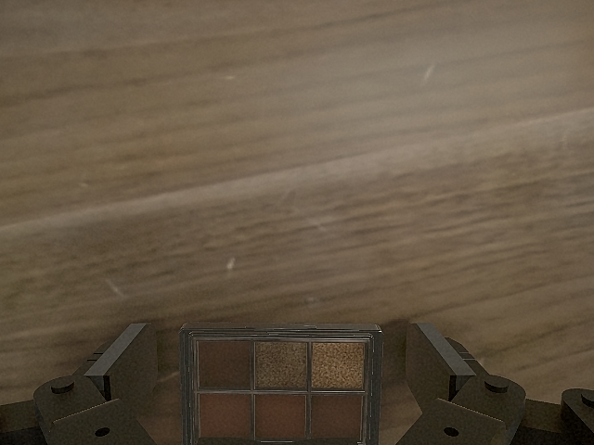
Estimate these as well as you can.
Q: Give the 3D distance separating the surface at (316, 10) and the surface at (349, 160). Give it in cm. Format: JSON
A: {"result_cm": 4.7}
Q: What distance is the surface at (316, 10) from the camera at, in cm? Format: JSON
A: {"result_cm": 13.3}
Q: Report the depth value at the surface at (449, 436). Give it in cm. Format: JSON
A: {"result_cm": 7.5}
Q: Estimate the distance from the camera to the surface at (319, 238). Give it in cm. Format: JSON
A: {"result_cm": 14.4}
